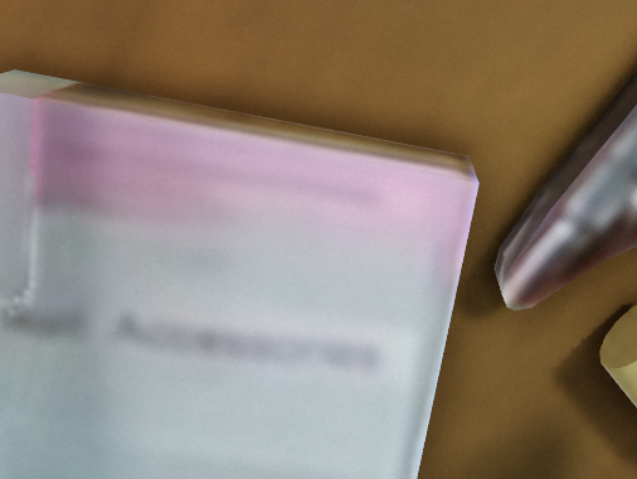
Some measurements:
A string stretched from the surface at [90, 352] to the surface at [87, 242] would measure 0.7 inches.
The distance separating the surface at [209, 34] and the surface at [72, 296] is roughly 1.7 inches.
Measured from the camera, the surface at [90, 352] is 5.3 inches away.
Judging by eye, the surface at [434, 354] is 5.1 inches from the camera.
Along the camera's viewing axis, the surface at [72, 296] is 5.2 inches out.
The distance between the lens and the surface at [360, 417] is 5.3 inches.
